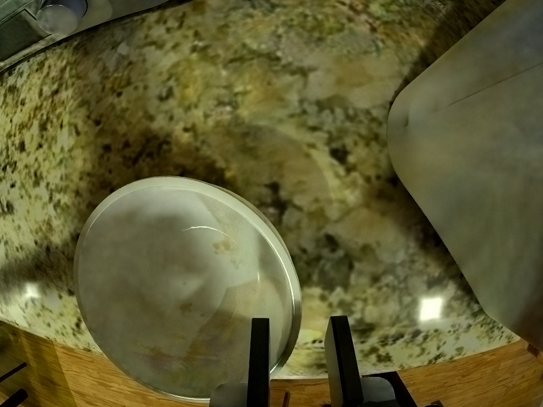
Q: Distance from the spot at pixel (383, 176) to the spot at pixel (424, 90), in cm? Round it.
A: About 7 cm apart.
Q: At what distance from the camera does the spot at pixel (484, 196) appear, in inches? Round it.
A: About 3 in.
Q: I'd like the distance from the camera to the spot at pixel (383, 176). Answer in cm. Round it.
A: The spot at pixel (383, 176) sits about 16 cm away.
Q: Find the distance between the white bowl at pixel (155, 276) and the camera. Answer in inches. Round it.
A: The white bowl at pixel (155, 276) sits about 6 in away.
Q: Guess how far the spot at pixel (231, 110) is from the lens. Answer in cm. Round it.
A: That's 16 cm.
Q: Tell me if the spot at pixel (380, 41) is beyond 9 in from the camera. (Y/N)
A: N
